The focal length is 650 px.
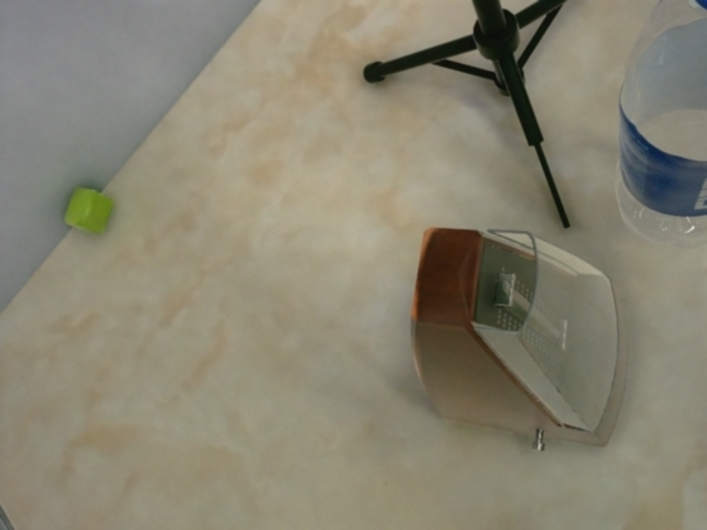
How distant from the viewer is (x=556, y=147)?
0.42 metres

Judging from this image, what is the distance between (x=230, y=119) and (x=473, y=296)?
1.192 feet

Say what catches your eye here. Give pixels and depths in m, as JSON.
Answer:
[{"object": "small green block", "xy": [94, 205], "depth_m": 0.524}]

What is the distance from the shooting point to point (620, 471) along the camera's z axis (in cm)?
36.3

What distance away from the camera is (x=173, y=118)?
54.7 cm

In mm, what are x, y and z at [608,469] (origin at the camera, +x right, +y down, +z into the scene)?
(143, 115, 366)

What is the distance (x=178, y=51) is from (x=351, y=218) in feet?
0.67

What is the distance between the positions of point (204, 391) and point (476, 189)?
0.784 ft

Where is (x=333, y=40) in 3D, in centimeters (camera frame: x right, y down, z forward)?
(-1.6, -17.6, 51.0)

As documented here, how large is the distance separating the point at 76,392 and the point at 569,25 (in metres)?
0.45

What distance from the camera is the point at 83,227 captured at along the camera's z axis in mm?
522

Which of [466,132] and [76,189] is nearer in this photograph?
[466,132]

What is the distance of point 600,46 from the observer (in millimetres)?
432

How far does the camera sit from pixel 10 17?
41.4 centimetres

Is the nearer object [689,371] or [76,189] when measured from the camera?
[689,371]

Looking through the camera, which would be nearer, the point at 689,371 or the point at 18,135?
the point at 689,371

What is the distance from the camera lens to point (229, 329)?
0.47 metres

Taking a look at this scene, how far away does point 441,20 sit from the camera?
1.576 feet
